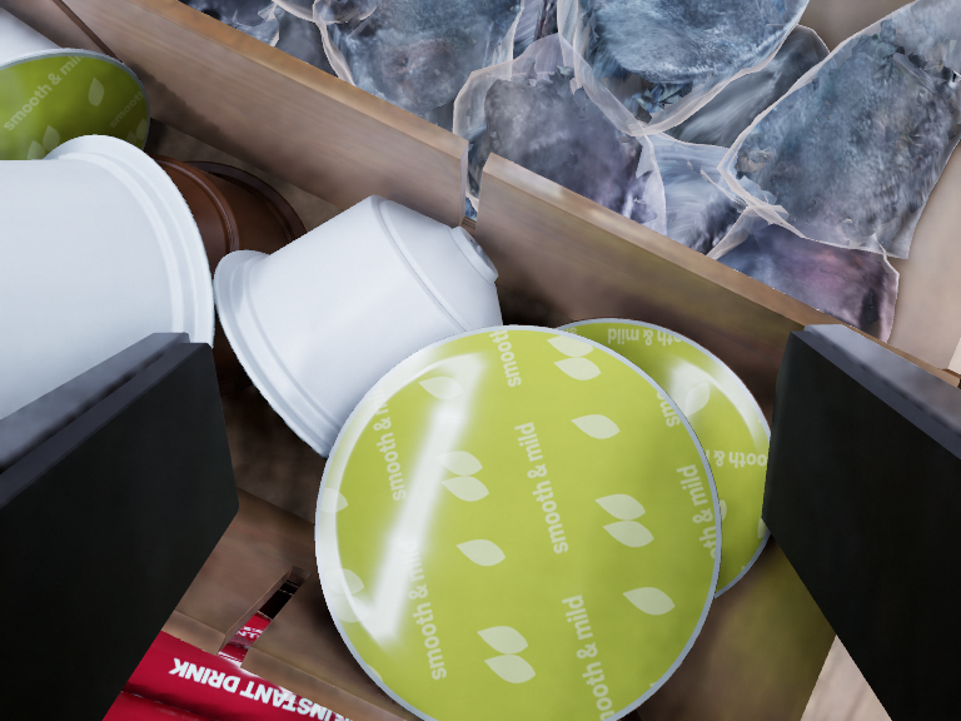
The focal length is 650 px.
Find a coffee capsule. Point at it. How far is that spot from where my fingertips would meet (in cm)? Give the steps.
Where the fingertips would meet: pixel (492, 426), depth ≈ 7.8 cm
Coffee capsule: pixel (561, 515), depth ≈ 8.6 cm
Ahead = object depth − fingertip depth = 8.6 − 7.8 = 0.8 cm
Right of the fingertips ≈ 0.9 cm
Down from the fingertips ≈ 1.2 cm
Distance = √(ahead² + right² + down²) = √(0.8² + 0.9² + 1.2²) = 1.7 cm
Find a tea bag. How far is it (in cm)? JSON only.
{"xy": [823, 137], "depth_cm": 9.9}
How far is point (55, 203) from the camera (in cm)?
8.8
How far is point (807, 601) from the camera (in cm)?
9.1
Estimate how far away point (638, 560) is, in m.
0.084
